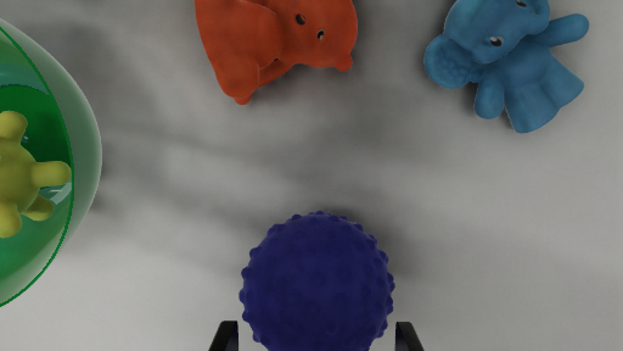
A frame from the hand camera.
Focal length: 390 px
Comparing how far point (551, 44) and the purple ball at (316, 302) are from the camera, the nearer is the purple ball at (316, 302).
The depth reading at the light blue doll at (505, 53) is 8.2 in.
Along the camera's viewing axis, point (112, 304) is 10.4 in out.
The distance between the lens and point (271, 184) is 9.9 in.
